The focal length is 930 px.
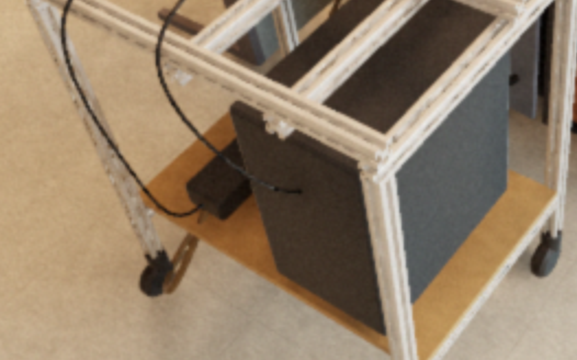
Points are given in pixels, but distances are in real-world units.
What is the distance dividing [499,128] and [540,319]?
0.31 metres

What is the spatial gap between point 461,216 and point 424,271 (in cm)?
7.5

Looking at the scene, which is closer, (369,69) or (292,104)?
(292,104)

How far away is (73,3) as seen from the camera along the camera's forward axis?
87.0cm

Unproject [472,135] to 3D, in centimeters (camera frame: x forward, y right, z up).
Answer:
(94.4, 18.9, 4.6)

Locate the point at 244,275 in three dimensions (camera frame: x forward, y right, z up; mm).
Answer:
(1294, -59, -130)

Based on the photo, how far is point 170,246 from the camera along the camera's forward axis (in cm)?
134.9

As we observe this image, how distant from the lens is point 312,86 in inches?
30.73

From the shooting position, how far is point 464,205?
1.00 metres

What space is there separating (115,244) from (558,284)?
623 mm

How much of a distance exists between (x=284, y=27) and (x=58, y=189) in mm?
454

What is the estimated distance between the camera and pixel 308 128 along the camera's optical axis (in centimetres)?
74.0

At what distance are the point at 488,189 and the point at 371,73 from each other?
0.25 meters

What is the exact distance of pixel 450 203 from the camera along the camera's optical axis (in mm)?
973

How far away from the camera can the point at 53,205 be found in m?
1.44

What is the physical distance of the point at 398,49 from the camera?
89.1cm

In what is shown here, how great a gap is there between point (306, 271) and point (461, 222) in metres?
0.18

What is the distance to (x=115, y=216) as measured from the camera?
1404 millimetres

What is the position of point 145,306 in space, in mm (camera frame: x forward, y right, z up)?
(1289, -190, -169)
